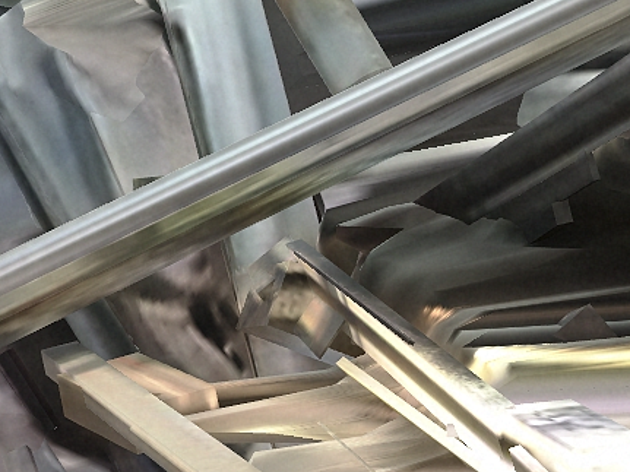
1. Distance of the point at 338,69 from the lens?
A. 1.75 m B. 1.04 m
A
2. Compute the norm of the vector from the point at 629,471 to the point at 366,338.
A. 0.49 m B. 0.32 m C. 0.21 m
A
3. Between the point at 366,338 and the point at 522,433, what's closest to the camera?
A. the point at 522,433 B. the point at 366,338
A
